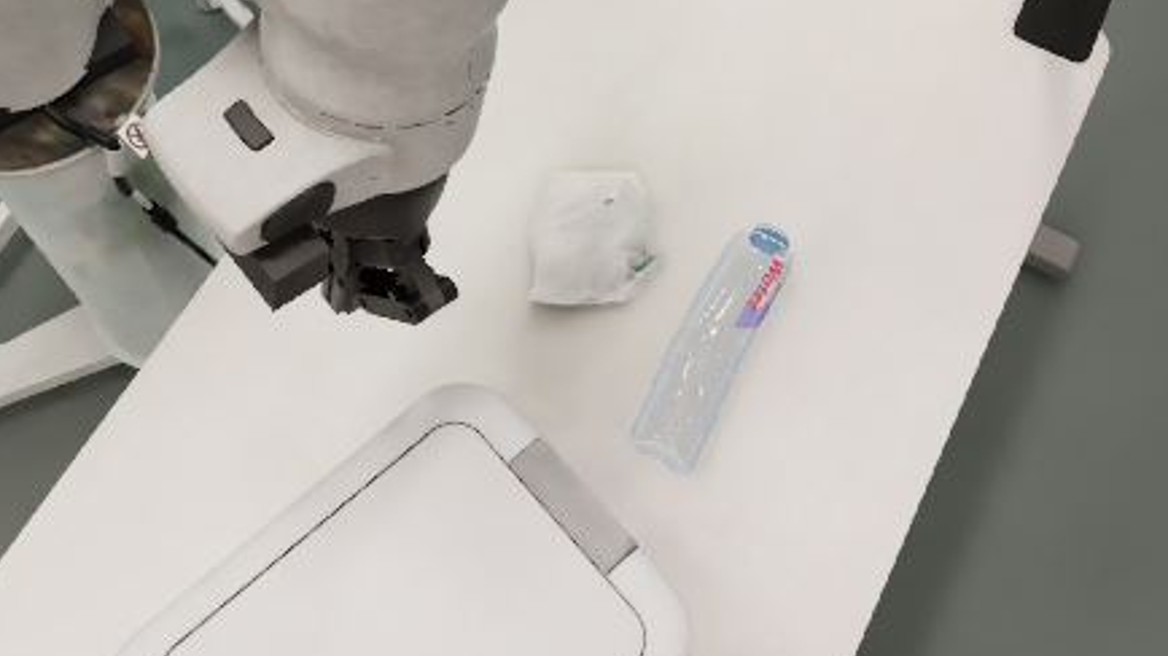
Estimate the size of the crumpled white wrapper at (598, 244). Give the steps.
Physical size ≈ 11.2 cm
Edge pixels: (598, 172), (598, 303)
Size in pixels = 303 - 172 = 131 px
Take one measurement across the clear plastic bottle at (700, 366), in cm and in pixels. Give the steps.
Physical size ≈ 20.6 cm
Edge pixels: (654, 464), (764, 234)
Size in pixels = sqrt((764 - 654)^2 + (464 - 234)^2) = 255 px
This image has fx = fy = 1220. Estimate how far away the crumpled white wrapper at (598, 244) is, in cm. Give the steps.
Depth = focal length * physical size / size in pixels = 1220 * 11.2 / 131 = 104.3 cm
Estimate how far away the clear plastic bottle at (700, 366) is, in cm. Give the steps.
Depth = focal length * physical size / size in pixels = 1220 * 20.6 / 255 = 98.6 cm
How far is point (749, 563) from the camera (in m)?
0.942
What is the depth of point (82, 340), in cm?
166.1
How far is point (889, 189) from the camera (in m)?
1.081
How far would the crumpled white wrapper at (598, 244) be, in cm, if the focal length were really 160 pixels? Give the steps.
Depth = focal length * physical size / size in pixels = 160 * 11.2 / 131 = 13.7 cm
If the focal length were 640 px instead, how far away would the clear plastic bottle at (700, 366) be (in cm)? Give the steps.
Depth = focal length * physical size / size in pixels = 640 * 20.6 / 255 = 51.7 cm
